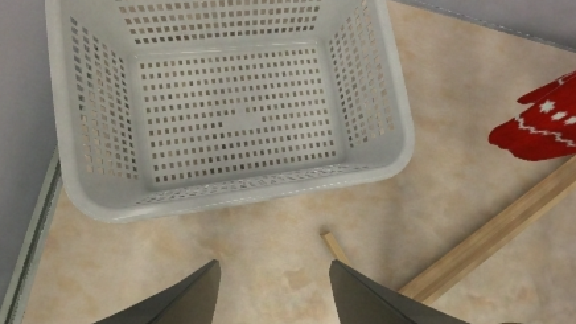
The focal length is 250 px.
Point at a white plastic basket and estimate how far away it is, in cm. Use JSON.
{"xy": [341, 1], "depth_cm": 32.7}
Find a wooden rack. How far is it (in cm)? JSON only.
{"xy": [571, 180], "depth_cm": 36.9}
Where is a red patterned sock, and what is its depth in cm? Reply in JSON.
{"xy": [571, 106], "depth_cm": 22.9}
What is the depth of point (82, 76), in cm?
25.8
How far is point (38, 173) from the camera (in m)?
0.376
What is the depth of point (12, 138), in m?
0.323
